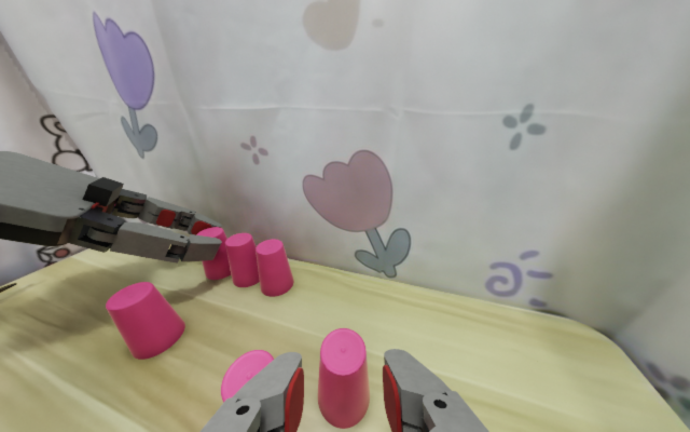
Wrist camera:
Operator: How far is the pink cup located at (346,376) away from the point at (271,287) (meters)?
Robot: It's about 0.21 m.
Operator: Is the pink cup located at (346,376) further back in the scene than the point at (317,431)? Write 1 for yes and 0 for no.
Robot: 0
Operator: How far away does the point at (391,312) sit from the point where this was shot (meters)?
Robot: 0.32 m, roughly.
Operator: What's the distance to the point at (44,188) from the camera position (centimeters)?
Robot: About 25 cm from the camera.
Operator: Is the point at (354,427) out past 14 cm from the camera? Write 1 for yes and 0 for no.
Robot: 1
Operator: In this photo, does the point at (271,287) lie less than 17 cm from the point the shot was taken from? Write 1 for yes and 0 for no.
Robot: 0
